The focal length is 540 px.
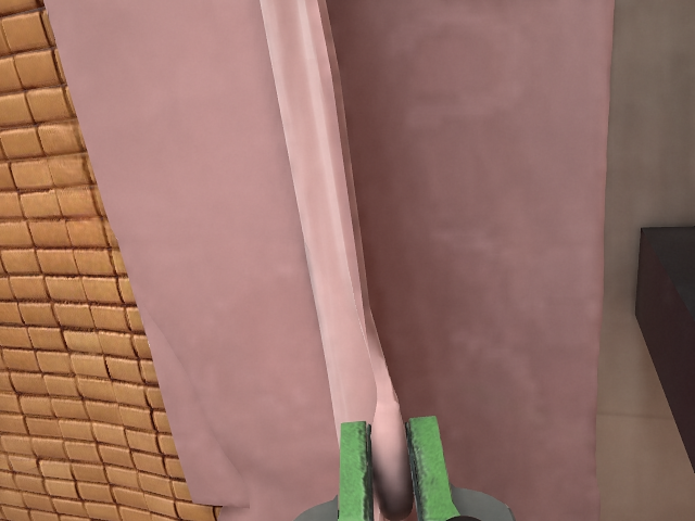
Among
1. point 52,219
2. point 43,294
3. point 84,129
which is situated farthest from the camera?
point 43,294

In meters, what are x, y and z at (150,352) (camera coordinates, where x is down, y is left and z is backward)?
(0.067, 0.144, -0.397)

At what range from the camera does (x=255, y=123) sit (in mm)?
274

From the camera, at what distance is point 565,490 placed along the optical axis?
1.086 feet

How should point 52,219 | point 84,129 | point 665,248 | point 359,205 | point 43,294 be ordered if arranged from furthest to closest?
point 665,248 > point 43,294 > point 52,219 > point 84,129 > point 359,205

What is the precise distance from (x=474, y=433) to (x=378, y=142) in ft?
0.605

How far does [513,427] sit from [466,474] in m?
0.047

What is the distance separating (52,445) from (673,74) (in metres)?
0.804

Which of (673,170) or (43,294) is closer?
(43,294)

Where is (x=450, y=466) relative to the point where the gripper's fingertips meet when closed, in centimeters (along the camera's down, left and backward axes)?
(7.5, -5.3, -19.2)

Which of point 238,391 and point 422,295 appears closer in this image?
point 422,295

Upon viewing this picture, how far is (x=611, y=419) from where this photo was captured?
2.896 feet

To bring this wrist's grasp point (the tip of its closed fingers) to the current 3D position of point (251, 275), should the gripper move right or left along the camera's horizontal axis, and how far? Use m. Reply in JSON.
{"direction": "left", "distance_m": 0.067}

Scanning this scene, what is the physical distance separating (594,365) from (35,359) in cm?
42.0

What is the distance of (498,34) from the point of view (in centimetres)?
24.8

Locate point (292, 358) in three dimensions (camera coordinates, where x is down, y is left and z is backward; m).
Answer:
(0.058, 0.032, -0.322)

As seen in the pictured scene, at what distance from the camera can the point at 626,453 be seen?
2.944ft

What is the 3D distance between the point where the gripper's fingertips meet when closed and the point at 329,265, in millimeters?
79

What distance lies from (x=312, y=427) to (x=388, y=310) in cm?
8.8

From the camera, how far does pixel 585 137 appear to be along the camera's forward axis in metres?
0.255

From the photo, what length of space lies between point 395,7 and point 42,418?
44.0 cm

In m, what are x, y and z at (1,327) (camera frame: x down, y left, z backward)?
(0.055, 0.283, -0.446)

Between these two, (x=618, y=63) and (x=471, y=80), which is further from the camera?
(x=618, y=63)

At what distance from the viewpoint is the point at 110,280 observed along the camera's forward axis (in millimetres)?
387

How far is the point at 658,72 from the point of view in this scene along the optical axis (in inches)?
27.08

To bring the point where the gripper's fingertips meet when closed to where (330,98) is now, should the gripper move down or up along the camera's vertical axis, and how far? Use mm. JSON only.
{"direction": "up", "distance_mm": 92}

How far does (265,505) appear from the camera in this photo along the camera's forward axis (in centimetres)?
39.5
